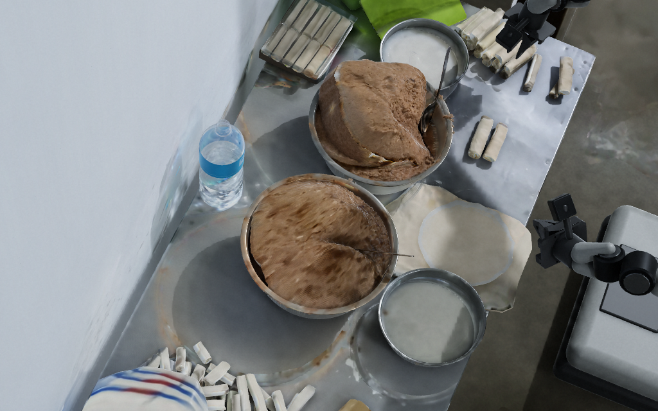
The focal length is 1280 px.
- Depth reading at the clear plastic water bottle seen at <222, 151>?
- 245 centimetres
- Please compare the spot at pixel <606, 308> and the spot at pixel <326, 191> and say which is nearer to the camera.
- the spot at pixel <326, 191>
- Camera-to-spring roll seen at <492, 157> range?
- 274 centimetres
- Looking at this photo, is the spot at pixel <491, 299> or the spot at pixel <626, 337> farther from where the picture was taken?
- the spot at pixel <626, 337>
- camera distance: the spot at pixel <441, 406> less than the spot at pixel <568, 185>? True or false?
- true
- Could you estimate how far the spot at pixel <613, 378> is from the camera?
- 305 centimetres
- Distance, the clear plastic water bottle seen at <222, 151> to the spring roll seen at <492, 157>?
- 63 centimetres
